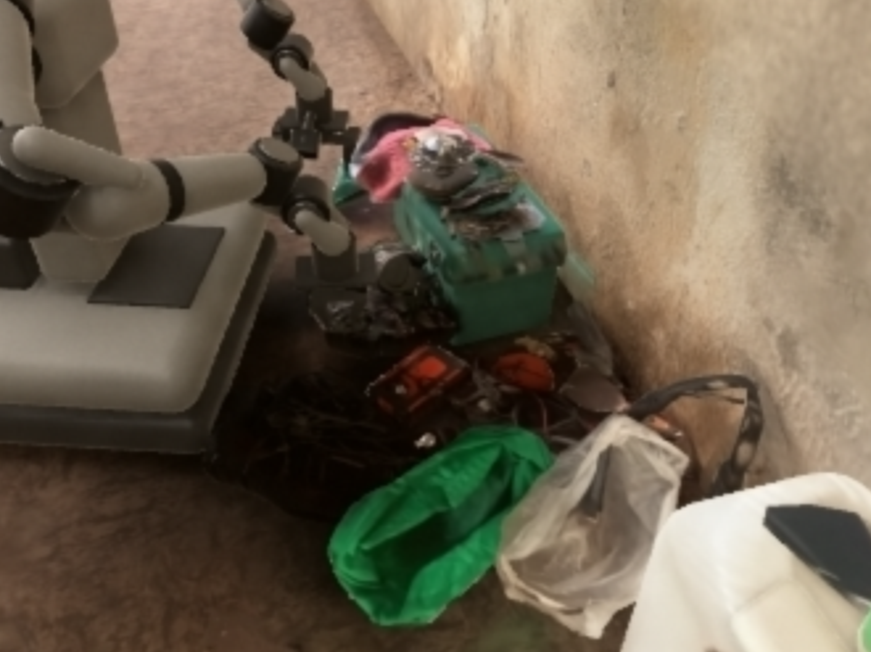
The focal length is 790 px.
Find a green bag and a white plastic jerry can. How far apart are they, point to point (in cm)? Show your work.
Green bag: pixel (447, 521), depth ≈ 100.1 cm
White plastic jerry can: pixel (716, 642), depth ≈ 62.5 cm
Gap in the image plane ≈ 21.1 cm
Depth gap = 100.1 - 62.5 = 37.6 cm
Distance = √(gap in the image plane² + depth gap²) = √(21.1² + 37.6²) = 43.1 cm
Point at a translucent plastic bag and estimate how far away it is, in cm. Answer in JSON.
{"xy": [589, 576], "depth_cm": 91.1}
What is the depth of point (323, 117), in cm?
120.9
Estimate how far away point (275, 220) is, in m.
1.66
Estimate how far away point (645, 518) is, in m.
0.94
